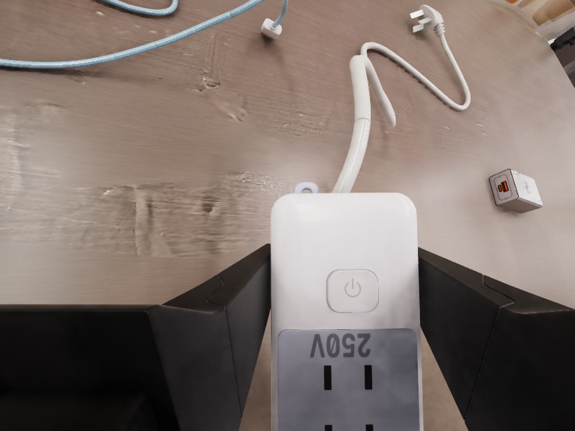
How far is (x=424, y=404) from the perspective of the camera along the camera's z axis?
182mm

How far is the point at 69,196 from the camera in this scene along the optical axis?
0.147 metres

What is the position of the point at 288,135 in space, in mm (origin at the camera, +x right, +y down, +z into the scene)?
(3, -67, 217)

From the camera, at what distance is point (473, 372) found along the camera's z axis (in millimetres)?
62

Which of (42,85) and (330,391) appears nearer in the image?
(330,391)

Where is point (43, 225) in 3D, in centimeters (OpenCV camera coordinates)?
(-11.9, 0.5, 13.9)

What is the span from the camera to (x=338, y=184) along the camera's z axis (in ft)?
0.339

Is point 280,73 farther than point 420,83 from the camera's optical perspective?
No

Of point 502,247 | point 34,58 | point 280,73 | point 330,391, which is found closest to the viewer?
point 330,391

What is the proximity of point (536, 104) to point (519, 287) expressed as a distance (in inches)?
17.75

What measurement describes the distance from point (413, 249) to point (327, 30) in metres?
0.299

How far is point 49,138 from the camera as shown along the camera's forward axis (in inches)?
6.03

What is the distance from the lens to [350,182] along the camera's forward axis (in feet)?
0.335

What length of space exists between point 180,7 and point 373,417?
29.2cm

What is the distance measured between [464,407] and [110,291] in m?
0.155

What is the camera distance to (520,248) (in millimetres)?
296

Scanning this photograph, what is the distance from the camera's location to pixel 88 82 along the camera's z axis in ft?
0.561
